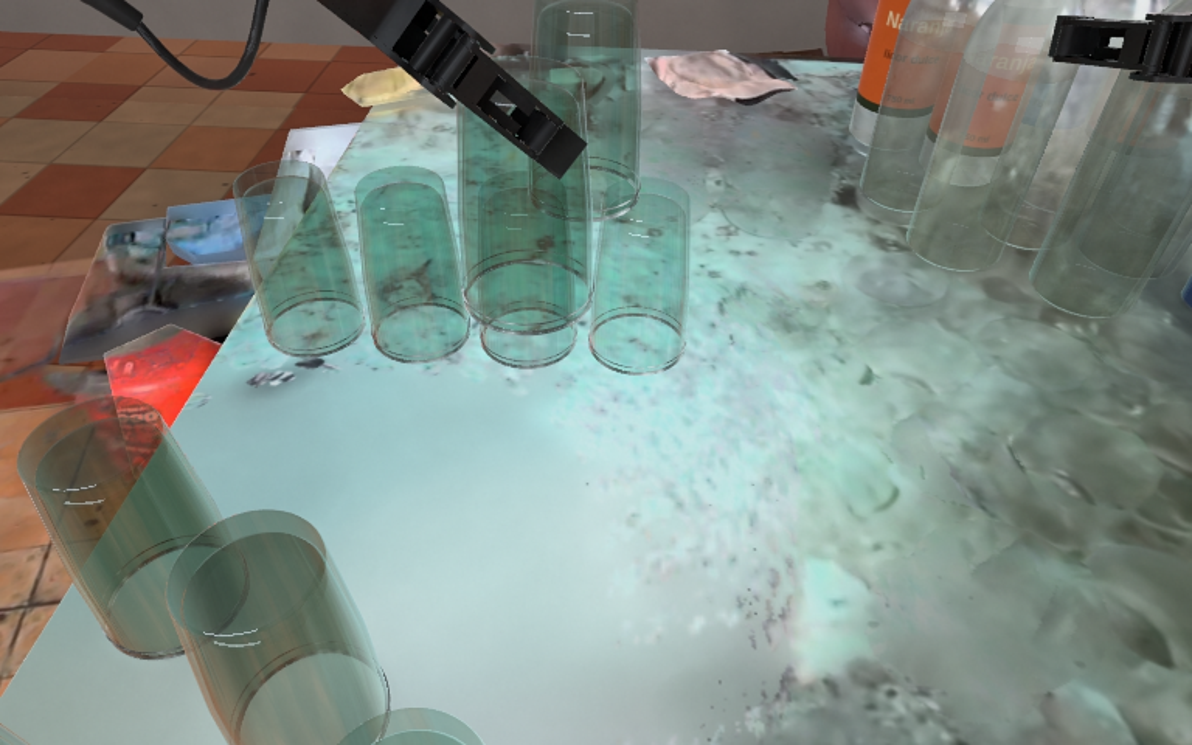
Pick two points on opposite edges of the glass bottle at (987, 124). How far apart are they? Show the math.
True span ≈ 7.0 cm
Endpoints: (946, 108), (1045, 148)
Apparent span = √((1045 − 946)² + (148 − 108)²) = 107 px
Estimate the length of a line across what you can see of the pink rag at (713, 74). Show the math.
True span ≈ 15.6 cm
Endpoints: (650, 65), (794, 86)
Apparent span = √((794 − 650)² + (86 − 65)²) = 146 px
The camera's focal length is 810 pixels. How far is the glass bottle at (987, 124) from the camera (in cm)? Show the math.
Distance = focal length × true span / apparent span = 810 × 7.0 / 107 = 53.0 cm
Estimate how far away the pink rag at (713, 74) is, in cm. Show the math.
Distance = focal length × true span / apparent span = 810 × 15.6 / 146 = 86.5 cm
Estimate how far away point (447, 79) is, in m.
0.273
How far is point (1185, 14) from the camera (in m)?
0.320
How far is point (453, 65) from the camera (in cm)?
27.1
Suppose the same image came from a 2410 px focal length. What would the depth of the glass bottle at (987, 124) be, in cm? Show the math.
Distance = focal length × true span / apparent span = 2410 × 7.0 / 107 = 157.7 cm
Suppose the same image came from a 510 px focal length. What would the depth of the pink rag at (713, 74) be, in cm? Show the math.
Distance = focal length × true span / apparent span = 510 × 15.6 / 146 = 54.5 cm
